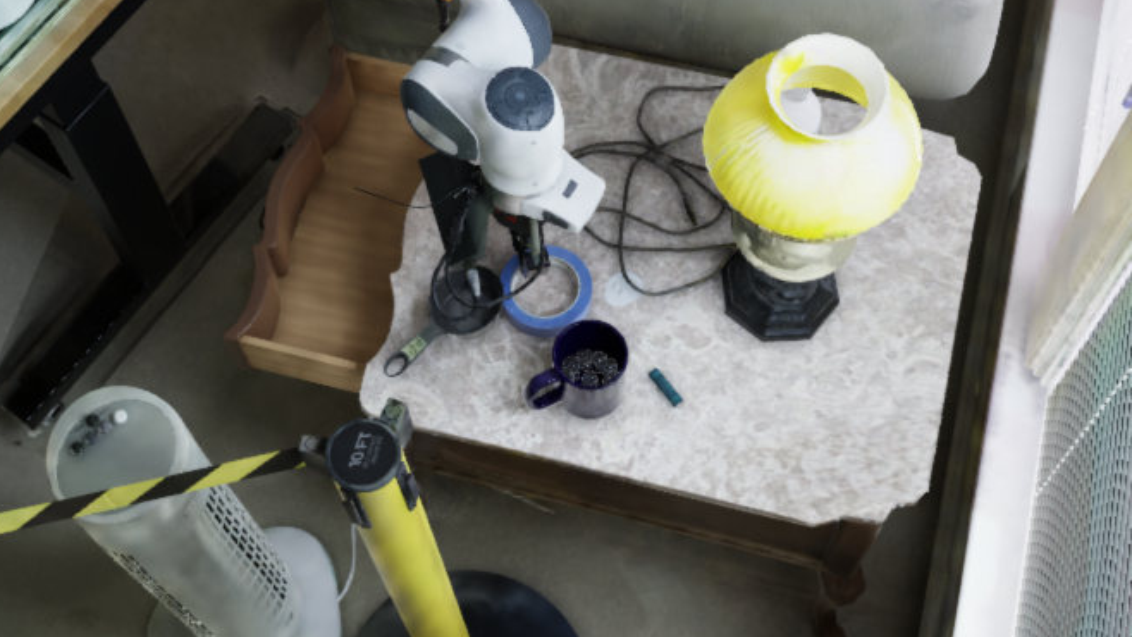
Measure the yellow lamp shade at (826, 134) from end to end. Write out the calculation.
Physical size ≈ 19.7 cm
Edges: (734, 208), (896, 79)
Size in pixels = sqrt((896 - 734)^2 + (208 - 79)^2) = 207 px
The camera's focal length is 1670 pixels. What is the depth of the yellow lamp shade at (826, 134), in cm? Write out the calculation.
Distance from the camera = focal length * physical size / size in pixels = 1670 * 19.7 / 207 = 158.9 cm
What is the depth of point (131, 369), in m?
2.554
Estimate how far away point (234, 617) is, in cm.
206.6
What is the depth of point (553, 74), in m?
2.091
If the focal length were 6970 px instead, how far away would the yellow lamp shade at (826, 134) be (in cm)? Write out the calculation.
Distance from the camera = focal length * physical size / size in pixels = 6970 * 19.7 / 207 = 663.3 cm
